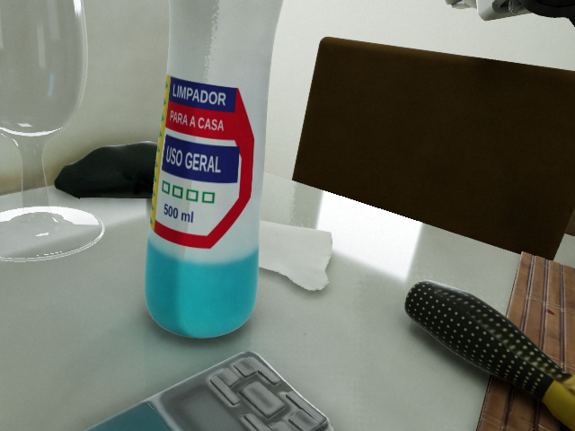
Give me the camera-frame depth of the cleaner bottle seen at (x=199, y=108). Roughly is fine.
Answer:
I'd estimate 20 cm.
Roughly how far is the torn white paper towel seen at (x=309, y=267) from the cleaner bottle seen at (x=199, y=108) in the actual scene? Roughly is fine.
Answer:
I'd say 17 cm.
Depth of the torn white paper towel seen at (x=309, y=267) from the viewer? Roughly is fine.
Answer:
Roughly 33 cm from the viewpoint.
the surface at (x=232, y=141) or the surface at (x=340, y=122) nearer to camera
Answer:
The surface at (x=232, y=141) is nearer the lens.
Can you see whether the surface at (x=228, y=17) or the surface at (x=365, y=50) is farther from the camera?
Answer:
The surface at (x=365, y=50) is deeper.
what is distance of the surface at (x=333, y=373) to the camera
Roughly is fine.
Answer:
Maybe 23 cm.
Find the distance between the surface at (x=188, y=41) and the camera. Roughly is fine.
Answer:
Approximately 19 cm.
